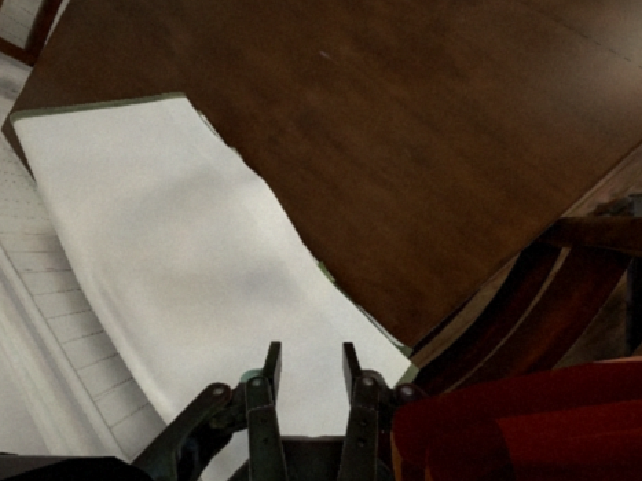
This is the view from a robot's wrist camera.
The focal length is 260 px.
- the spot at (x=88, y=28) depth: 0.54 metres
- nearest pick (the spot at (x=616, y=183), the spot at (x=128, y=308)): The spot at (x=128, y=308)
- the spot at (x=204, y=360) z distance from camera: 0.28 metres
